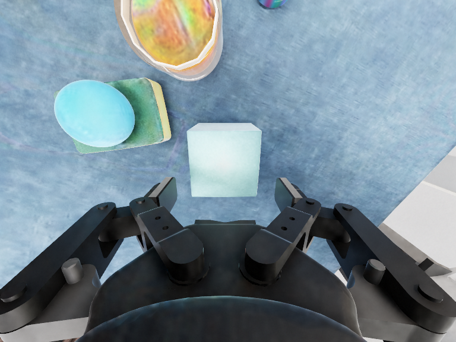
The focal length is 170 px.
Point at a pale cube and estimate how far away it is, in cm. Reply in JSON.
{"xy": [222, 149], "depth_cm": 16.8}
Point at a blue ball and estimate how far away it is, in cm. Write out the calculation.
Position in the image: (91, 116)
Opposite edges: (80, 142), (108, 84)
Apparent size = √((108 - 80)² + (142 - 84)²) = 64 px
Physical size ≈ 5.7 cm
Depth = focal length × physical size / apparent size = 170 × 5.7 / 64 = 15.1 cm
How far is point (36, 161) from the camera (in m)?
0.245
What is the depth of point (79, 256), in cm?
6.9
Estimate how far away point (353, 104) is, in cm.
22.0
